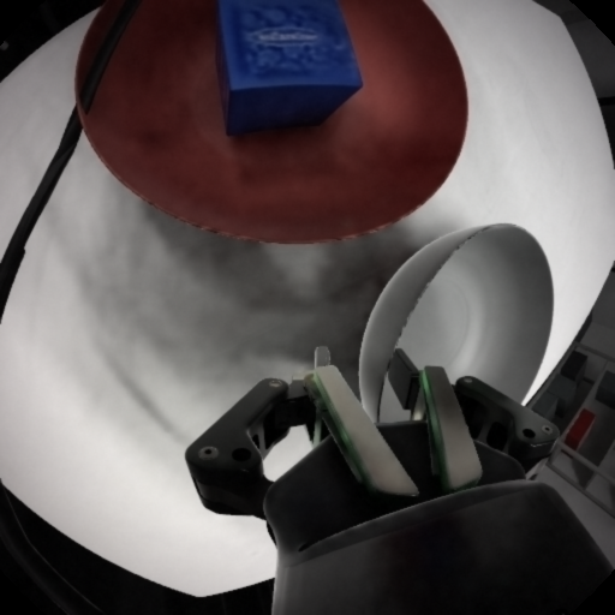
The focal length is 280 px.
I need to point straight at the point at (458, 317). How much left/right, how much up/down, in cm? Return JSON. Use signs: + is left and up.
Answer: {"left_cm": -9, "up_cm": 1}
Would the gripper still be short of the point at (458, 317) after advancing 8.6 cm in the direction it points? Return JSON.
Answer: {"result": false}
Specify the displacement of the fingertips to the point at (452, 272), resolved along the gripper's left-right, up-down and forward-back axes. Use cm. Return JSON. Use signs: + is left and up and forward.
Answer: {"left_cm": -8, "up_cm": 5, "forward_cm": 4}
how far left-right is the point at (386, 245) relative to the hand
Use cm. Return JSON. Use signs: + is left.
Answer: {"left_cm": -2}
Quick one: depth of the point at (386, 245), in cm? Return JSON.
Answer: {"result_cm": 18}
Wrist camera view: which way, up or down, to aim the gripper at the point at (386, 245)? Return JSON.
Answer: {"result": "up"}
